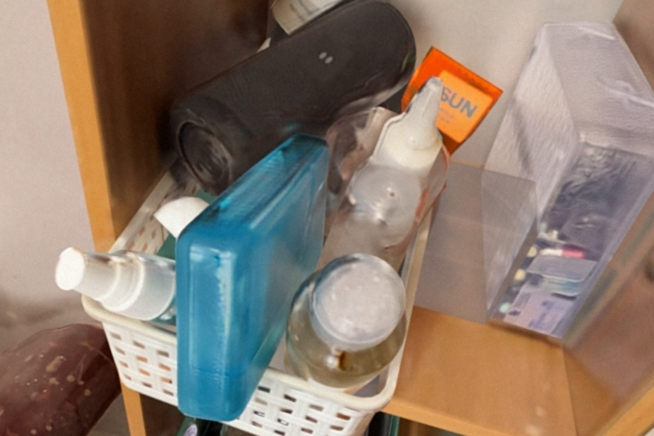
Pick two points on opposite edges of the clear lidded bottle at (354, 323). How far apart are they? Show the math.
Physical size ~ 4.0 cm
Endpoints: (288, 312), (406, 332)
Apparent size = sqrt((406 - 288)**2 + (332 - 312)**2) = 120 px
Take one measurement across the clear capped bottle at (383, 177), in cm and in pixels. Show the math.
Physical size ~ 3.1 cm
Endpoints: (358, 167), (429, 195)
Apparent size = sqrt((429 - 358)**2 + (195 - 167)**2) = 76 px
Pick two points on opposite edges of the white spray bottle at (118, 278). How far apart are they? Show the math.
Physical size ~ 2.4 cm
Endpoints: (112, 311), (125, 249)
Apparent size = sqrt((125 - 112)**2 + (311 - 249)**2) = 63 px
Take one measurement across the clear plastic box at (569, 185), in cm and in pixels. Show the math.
Physical size ~ 17.7 cm
Endpoints: (514, 324), (626, 45)
Apparent size = sqrt((626 - 514)**2 + (324 - 45)**2) = 301 px
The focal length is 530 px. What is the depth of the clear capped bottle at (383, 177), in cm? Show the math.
Distance = focal length * physical size / apparent size = 530 * 3.1 / 76 = 21.6 cm
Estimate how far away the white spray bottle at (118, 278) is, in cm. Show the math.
Distance = focal length * physical size / apparent size = 530 * 2.4 / 63 = 20.2 cm
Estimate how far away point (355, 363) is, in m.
0.170
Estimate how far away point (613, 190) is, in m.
0.258
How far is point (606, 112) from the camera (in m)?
0.265
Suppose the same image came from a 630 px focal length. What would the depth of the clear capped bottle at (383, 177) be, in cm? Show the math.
Distance = focal length * physical size / apparent size = 630 * 3.1 / 76 = 25.7 cm
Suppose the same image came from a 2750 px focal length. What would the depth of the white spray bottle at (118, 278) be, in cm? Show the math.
Distance = focal length * physical size / apparent size = 2750 * 2.4 / 63 = 104.8 cm
